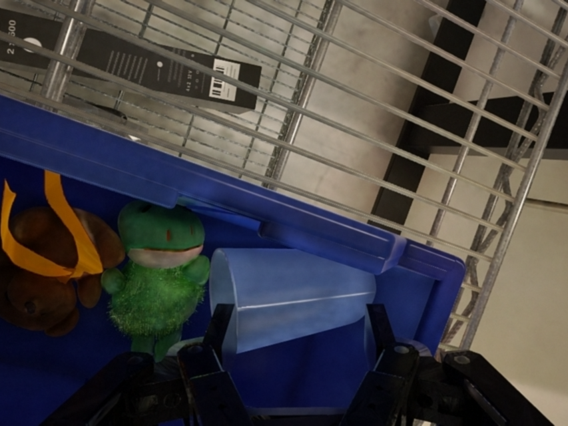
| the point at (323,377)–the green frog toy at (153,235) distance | 116mm |
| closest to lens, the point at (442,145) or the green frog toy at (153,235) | The green frog toy at (153,235) |
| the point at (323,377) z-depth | 263mm |
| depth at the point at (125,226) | 222mm |
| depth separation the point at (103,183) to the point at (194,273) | 112mm |
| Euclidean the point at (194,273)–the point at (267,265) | 32mm |
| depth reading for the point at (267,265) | 228mm |
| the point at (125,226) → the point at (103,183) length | 112mm |
